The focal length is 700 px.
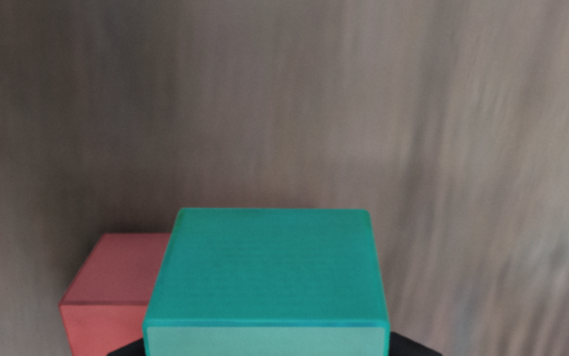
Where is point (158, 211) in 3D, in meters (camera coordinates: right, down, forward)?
(-0.030, 0.008, 0.170)

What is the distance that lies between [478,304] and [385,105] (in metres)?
0.058

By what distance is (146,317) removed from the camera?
0.269ft

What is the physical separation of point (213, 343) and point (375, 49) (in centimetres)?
8.5

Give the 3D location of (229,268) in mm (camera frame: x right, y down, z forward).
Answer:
(-7, 12, 91)

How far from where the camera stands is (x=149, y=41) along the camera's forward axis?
152 mm

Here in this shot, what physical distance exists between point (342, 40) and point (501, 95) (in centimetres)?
3.6

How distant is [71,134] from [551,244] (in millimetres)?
115

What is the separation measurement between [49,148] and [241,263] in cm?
9.1

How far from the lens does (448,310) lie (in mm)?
175

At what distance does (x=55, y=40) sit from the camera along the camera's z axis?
0.154 metres

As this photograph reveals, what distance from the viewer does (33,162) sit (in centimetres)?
16.8

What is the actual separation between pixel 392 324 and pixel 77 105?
9.4 centimetres

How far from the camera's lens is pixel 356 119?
0.507ft

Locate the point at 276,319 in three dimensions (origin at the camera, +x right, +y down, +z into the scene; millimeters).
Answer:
(-1, 16, 81)

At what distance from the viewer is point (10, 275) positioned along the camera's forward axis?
0.184 metres

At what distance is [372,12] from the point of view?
0.473ft

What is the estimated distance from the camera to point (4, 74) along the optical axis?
159mm
